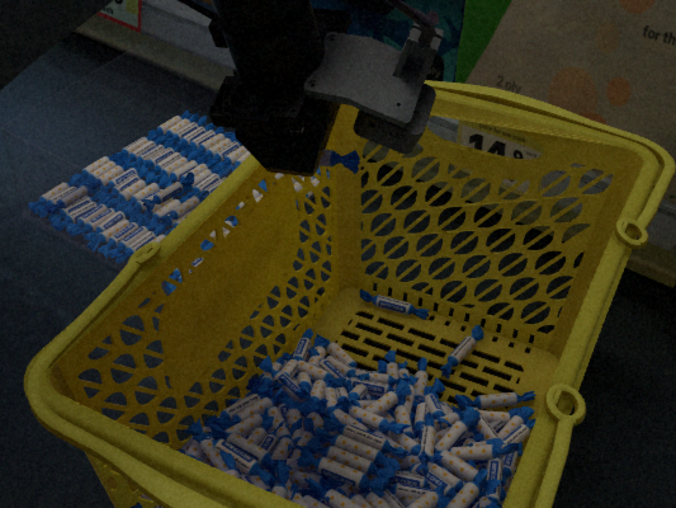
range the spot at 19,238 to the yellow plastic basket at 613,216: 0.619 meters
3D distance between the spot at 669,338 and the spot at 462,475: 0.320 meters
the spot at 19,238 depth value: 1.033 meters
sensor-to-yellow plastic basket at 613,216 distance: 0.829 meters
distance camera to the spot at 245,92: 0.606 meters
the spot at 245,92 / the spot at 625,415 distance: 0.481 meters
